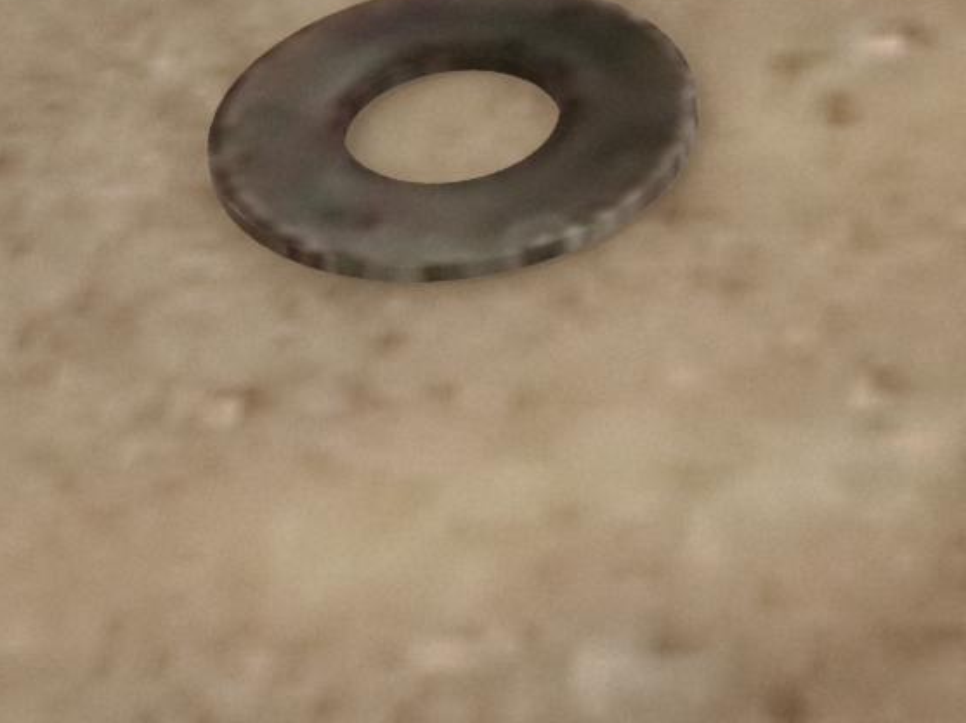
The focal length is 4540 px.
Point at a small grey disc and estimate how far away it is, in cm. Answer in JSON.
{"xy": [580, 181], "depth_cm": 50.5}
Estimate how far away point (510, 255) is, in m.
0.49
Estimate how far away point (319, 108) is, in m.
0.52
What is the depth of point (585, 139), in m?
0.51
